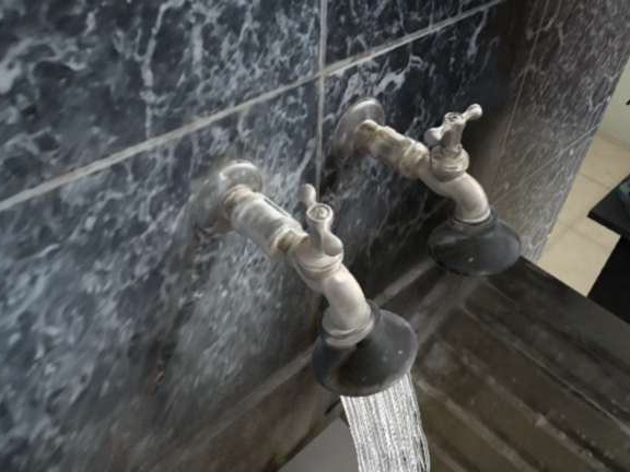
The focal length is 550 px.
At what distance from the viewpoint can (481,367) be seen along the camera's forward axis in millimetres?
734

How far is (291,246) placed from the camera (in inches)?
14.51

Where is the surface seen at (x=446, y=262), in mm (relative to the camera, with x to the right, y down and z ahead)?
(104, 21, 432)

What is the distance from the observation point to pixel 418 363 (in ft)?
2.50

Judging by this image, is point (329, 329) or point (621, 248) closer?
point (329, 329)

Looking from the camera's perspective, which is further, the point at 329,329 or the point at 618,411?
the point at 618,411

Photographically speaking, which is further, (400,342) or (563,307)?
(563,307)

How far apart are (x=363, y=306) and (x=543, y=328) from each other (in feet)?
1.55

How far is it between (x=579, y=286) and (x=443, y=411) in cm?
135.6

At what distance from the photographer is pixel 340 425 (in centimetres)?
75.5

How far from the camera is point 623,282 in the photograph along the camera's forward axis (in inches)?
33.43

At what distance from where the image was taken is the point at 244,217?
38.7cm

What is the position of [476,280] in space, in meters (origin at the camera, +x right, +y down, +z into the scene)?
(0.231, 0.063, 0.783)

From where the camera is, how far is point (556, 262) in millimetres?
1938

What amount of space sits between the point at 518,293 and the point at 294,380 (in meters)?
0.34

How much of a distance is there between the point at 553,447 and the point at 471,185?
423 mm

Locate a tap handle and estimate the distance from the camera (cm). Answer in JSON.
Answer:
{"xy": [450, 129], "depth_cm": 39.2}

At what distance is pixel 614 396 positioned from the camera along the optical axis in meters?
0.67
